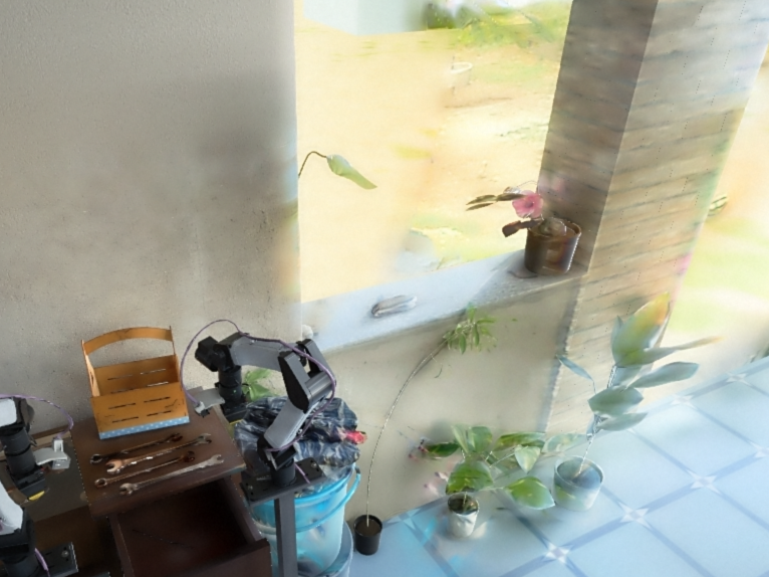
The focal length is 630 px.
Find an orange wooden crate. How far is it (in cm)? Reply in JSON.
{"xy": [135, 368], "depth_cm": 180.3}
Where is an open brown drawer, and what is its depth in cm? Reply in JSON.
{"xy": [216, 571], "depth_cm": 143.4}
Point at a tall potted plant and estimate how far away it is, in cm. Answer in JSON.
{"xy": [364, 543], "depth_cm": 259.9}
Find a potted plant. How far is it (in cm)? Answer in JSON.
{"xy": [464, 513], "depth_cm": 265.4}
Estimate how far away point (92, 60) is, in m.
1.398
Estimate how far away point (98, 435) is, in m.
1.752
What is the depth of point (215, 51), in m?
1.500
